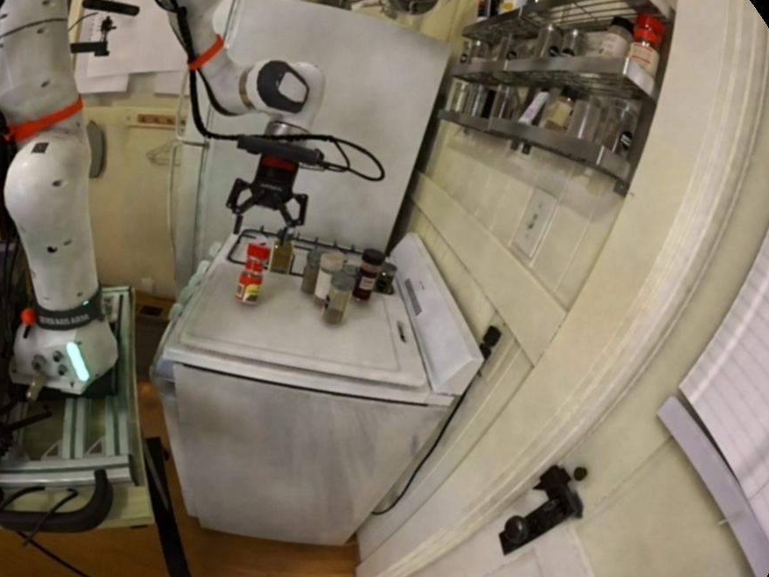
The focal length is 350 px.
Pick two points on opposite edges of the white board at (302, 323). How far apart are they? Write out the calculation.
Physical size ≈ 44.9 cm
Edges: (193, 301), (416, 346)
Size in the image = √((416 - 193)² + (346 - 301)²) = 227 px
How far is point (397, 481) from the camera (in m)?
0.929
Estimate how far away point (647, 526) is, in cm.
28.7
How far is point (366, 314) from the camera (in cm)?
74.3
